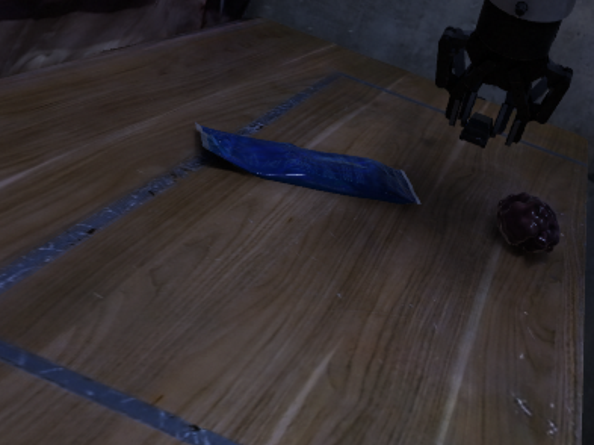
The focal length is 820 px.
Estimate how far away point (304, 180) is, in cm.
96.5
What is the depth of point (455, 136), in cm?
137.4
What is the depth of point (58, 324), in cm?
59.3
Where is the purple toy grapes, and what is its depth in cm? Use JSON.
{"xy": [529, 226], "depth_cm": 96.1}
